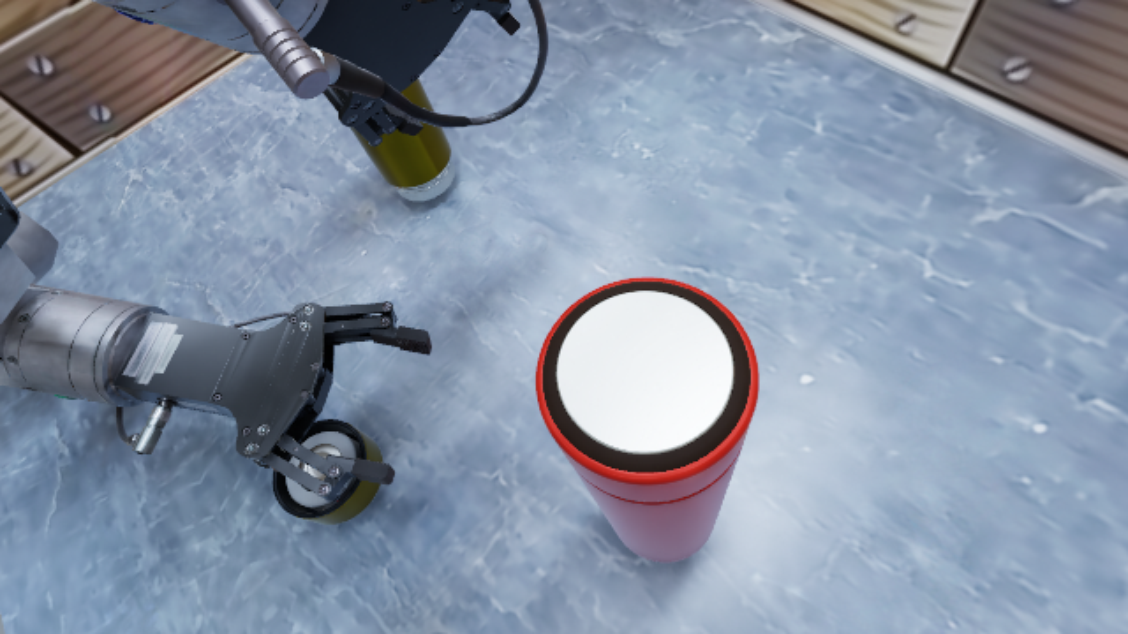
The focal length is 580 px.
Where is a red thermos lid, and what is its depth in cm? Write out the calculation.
Pixel: (665, 379)
Edges: (569, 307), (728, 466)
Apparent size = sqrt((728 - 569)**2 + (466 - 307)**2) = 225 px
Physical size ~ 6.6 cm
Distance = focal length * physical size / apparent size = 580 * 6.6 / 225 = 17.0 cm
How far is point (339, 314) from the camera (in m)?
0.33
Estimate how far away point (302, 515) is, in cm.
36.8
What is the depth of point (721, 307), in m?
0.17
